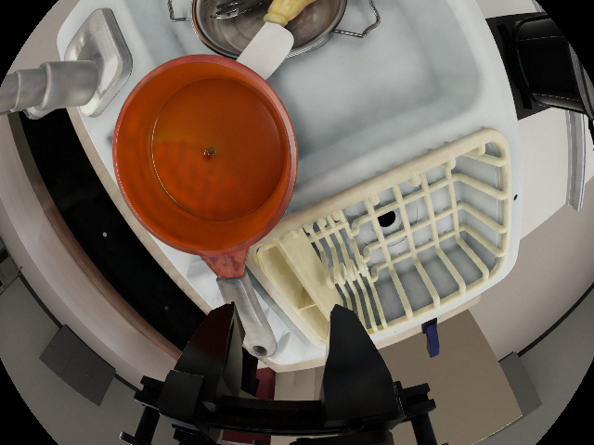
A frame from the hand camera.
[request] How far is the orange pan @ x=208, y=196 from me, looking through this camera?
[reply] Maybe 11.8 centimeters.
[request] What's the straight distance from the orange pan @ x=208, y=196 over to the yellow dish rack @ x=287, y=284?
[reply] That's roughly 7.9 centimeters.
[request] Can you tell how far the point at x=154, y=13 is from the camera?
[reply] Estimated at 9.1 centimeters.
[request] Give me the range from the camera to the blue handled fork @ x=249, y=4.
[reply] Somewhere near 9.7 centimeters.
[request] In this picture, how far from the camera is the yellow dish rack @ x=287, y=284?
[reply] 15.1 centimeters, roughly.
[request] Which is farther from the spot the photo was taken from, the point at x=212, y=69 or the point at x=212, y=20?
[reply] The farther one is the point at x=212, y=20.
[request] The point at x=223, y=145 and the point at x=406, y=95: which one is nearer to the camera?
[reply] That's the point at x=223, y=145.
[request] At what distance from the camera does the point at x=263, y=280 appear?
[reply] It's about 13.9 centimeters away.
